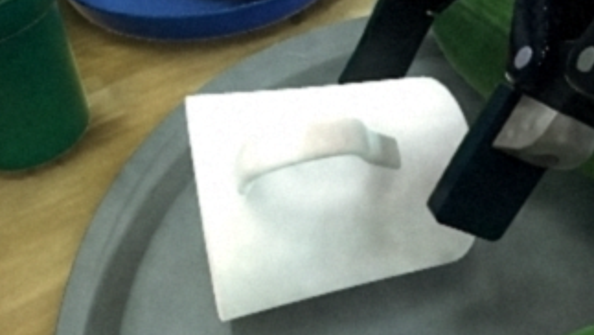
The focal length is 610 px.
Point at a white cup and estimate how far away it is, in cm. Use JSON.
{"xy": [298, 157], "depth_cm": 14.0}
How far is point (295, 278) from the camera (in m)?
0.176
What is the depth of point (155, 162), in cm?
25.5
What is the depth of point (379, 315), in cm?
20.7
